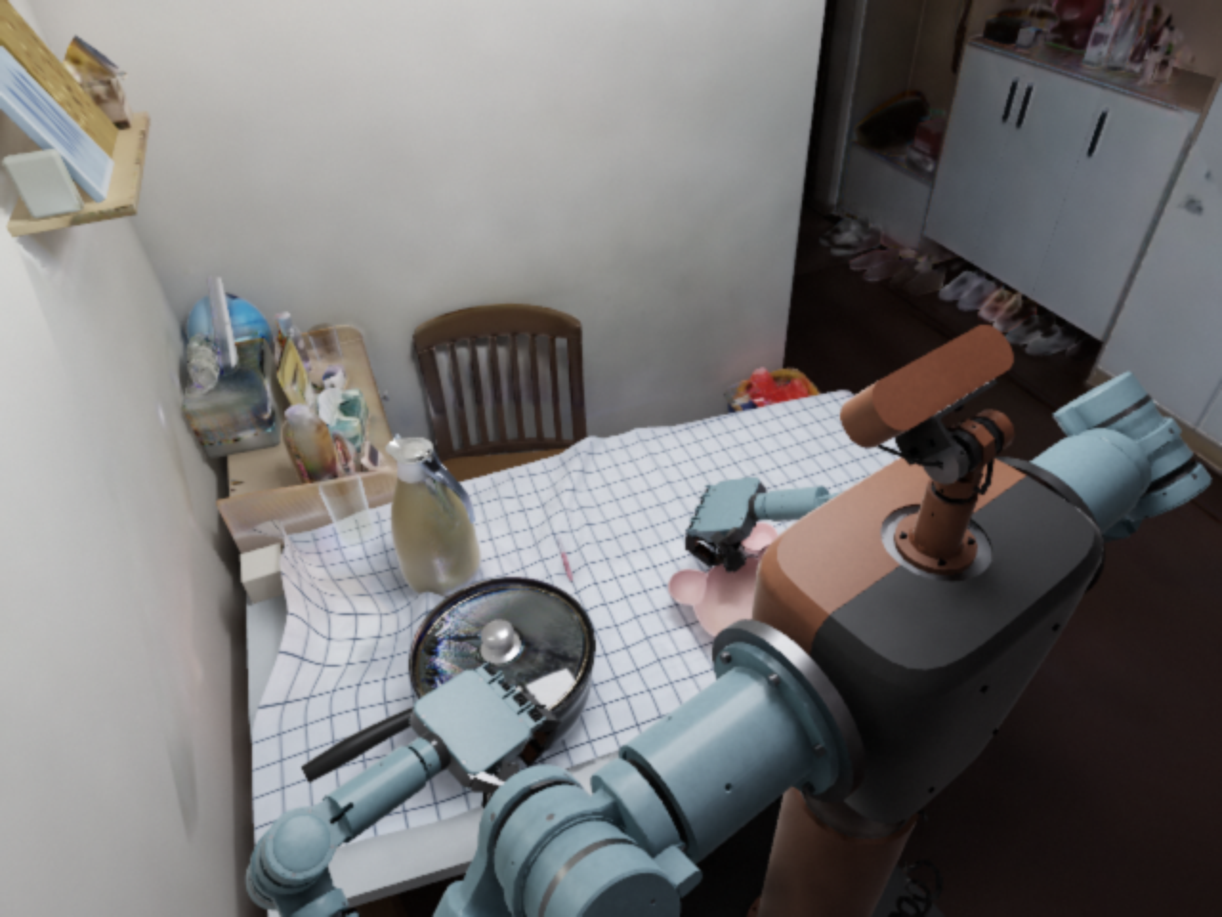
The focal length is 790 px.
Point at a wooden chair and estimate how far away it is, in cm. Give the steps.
Pixel: (537, 323)
Edges: (427, 403), (582, 368)
Apparent size = √((582 − 427)² + (403 − 368)²) = 159 px
Physical size ≈ 42.9 cm
Depth = focal length × physical size ÷ apparent size = 790 × 42.9 ÷ 159 = 213.2 cm
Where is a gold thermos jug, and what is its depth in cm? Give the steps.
Pixel: (443, 528)
Edges: (391, 522), (473, 509)
Apparent size = √((473 − 391)² + (522 − 509)²) = 83 px
Physical size ≈ 14.2 cm
Depth = focal length × physical size ÷ apparent size = 790 × 14.2 ÷ 83 = 135.2 cm
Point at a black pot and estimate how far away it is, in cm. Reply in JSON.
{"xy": [579, 700], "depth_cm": 110.5}
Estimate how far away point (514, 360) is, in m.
2.130
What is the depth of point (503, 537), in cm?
147.5
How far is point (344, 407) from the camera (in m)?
1.627
